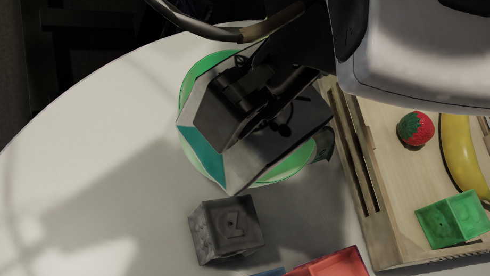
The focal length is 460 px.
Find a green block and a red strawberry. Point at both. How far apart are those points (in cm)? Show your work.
Green block: at (451, 222), depth ≈ 55.4 cm
Red strawberry: at (411, 133), depth ≈ 61.6 cm
Gap across the image ≈ 11.4 cm
Depth gap = 61.6 - 55.4 = 6.2 cm
Total distance = √(gap across the image² + depth gap²) = √(11.4² + 6.2²) = 13.0 cm
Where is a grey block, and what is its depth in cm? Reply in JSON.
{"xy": [225, 221], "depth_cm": 45.2}
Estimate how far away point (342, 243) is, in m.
0.549
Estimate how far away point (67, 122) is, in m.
0.486
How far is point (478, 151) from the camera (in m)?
0.684
